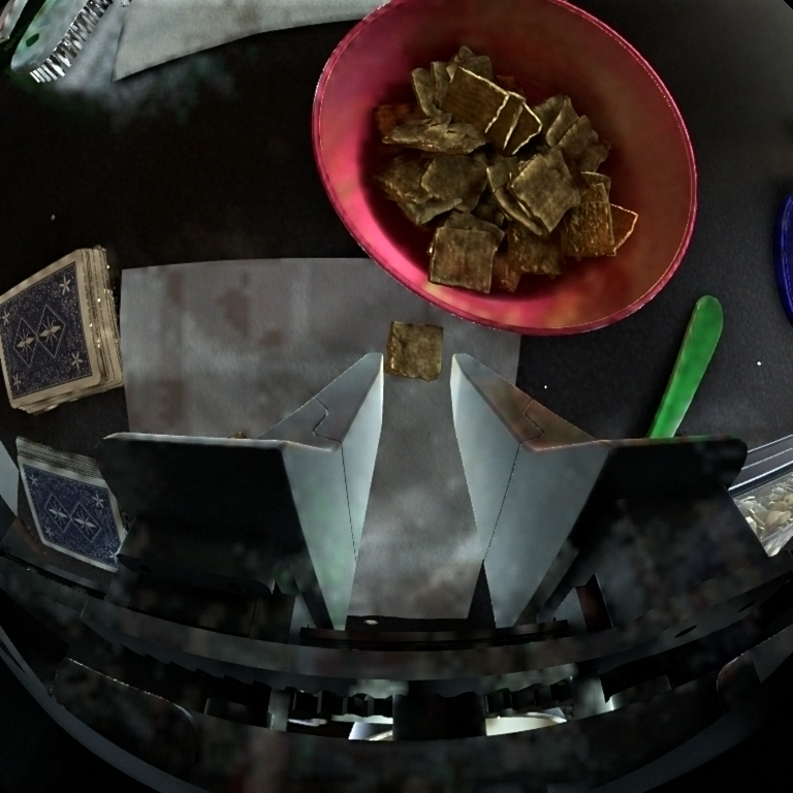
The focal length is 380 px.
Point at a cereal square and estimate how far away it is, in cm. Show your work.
Pixel: (410, 343)
Edge pixels: (412, 378), (416, 323)
Span in the image = sqrt((416 - 412)^2 + (378 - 323)^2) = 55 px
Actual span: about 2.0 cm
Depth = focal length * actual span / span in the image = 380 * 2.0 / 55 = 13.8 cm
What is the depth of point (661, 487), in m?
0.04
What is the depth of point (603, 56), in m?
0.08
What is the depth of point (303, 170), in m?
0.12
